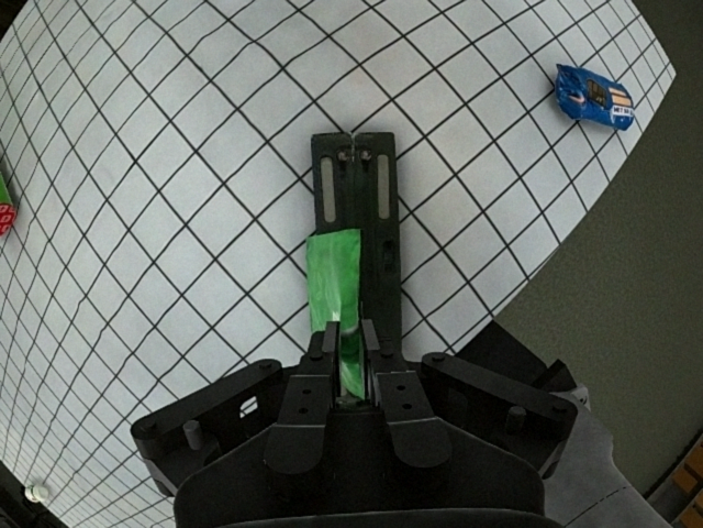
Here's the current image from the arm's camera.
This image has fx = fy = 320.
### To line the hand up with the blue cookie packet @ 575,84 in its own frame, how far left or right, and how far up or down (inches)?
7in right and 7in up

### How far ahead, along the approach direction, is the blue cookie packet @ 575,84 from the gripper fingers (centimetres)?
~6cm

